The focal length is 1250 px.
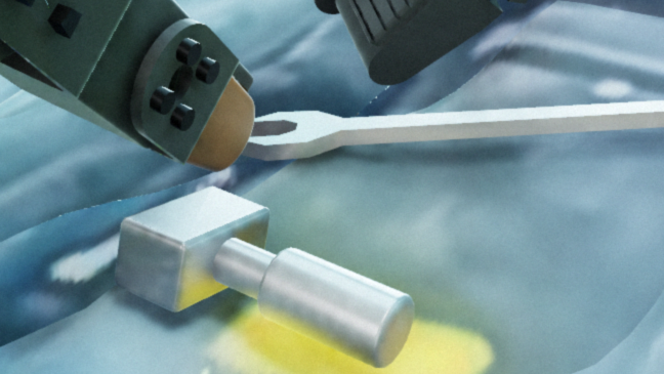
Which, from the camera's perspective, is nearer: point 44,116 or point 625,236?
point 625,236

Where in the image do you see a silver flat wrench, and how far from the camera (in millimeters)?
[296, 133], 242 millimeters

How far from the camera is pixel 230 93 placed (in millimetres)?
220

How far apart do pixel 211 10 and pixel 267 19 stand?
14mm

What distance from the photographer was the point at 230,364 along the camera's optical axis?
0.177 m

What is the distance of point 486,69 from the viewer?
27.9 cm

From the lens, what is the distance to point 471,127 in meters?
0.239

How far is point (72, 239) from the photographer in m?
0.255

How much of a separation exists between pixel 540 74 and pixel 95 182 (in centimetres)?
9.6

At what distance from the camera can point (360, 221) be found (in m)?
0.223

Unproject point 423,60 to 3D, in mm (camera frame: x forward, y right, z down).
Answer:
(269, 20, -27)

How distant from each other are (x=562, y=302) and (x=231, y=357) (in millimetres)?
56

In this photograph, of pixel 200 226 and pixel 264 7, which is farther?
pixel 264 7

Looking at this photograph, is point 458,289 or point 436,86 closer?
point 458,289

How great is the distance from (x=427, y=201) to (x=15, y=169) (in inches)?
3.06

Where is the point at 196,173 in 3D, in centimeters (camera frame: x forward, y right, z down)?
(26.3, -2.8, -0.3)

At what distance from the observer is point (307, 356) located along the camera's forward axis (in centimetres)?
18.6

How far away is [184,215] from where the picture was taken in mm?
183
